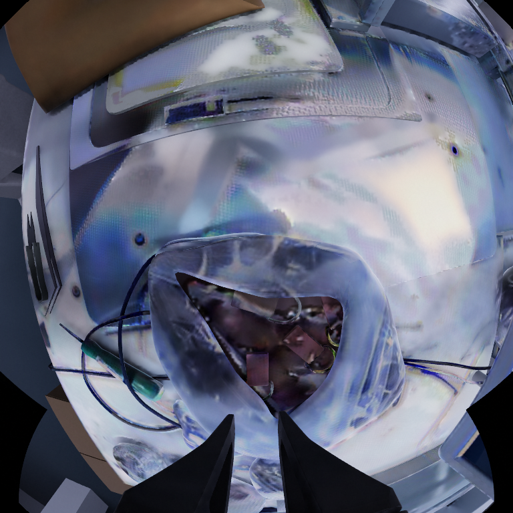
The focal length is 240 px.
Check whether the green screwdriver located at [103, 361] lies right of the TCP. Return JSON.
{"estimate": false}
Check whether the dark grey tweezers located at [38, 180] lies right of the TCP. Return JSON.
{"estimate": false}
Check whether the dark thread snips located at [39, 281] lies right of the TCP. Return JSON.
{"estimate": false}
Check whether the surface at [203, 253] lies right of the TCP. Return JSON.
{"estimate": false}
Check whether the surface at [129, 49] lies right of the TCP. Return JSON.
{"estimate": false}
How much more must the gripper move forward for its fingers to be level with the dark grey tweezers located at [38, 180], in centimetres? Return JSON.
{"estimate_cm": 8.2}
